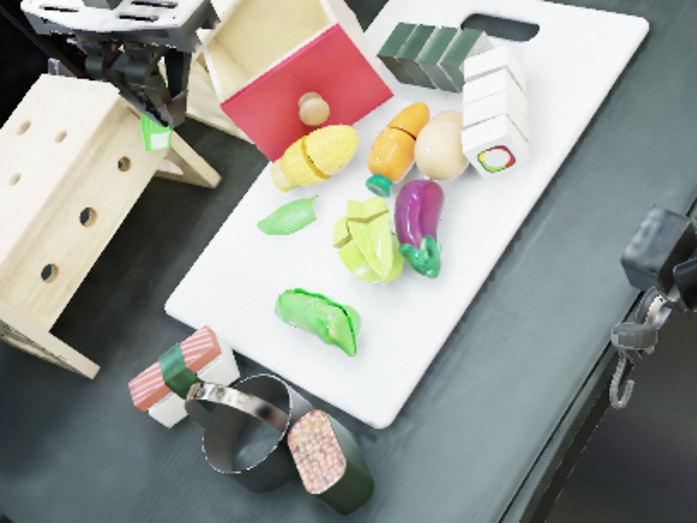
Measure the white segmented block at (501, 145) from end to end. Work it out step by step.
Actual span: about 4.2 cm
Opposite edges: (467, 159), (522, 137)
Apparent span = sqrt((522 - 467)^2 + (159 - 137)^2) = 59 px
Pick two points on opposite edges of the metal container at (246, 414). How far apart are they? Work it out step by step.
Actual span: about 7.8 cm
Opposite edges: (230, 479), (256, 375)
Apparent span = sqrt((256 - 230)^2 + (479 - 375)^2) = 107 px
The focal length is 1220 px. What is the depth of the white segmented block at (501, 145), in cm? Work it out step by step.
Depth = focal length * actual span / apparent span = 1220 * 4.2 / 59 = 86.8 cm
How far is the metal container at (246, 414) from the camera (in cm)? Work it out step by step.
Depth = focal length * actual span / apparent span = 1220 * 7.8 / 107 = 88.9 cm
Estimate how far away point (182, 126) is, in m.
1.147
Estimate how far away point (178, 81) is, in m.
0.895
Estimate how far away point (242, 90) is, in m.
0.953
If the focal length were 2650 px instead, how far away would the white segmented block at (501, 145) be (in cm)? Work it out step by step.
Depth = focal length * actual span / apparent span = 2650 * 4.2 / 59 = 188.6 cm
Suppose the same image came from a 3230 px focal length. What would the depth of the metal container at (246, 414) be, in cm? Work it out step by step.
Depth = focal length * actual span / apparent span = 3230 * 7.8 / 107 = 235.5 cm
